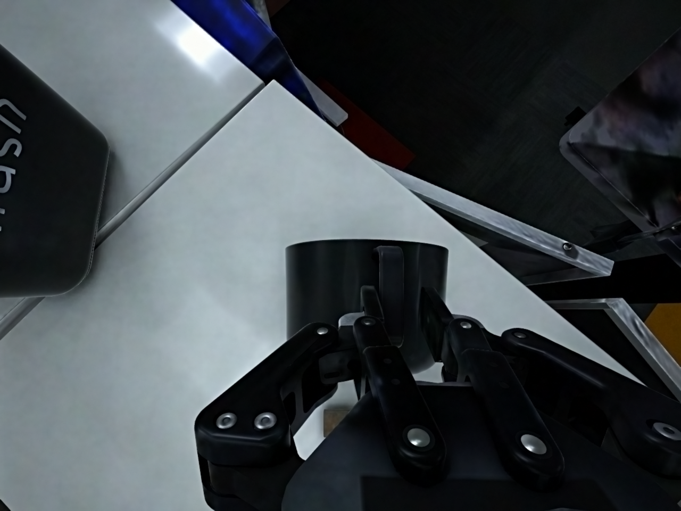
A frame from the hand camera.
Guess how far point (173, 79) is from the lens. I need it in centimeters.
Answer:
Roughly 34.7 centimetres
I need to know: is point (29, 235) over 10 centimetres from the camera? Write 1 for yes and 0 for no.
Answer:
1
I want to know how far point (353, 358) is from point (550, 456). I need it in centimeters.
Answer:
Roughly 6.7 centimetres
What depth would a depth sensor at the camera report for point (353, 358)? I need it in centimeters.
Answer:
Roughly 12.1 centimetres
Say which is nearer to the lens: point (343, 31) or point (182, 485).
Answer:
Point (182, 485)
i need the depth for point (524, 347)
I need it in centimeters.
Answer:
Roughly 11.2 centimetres
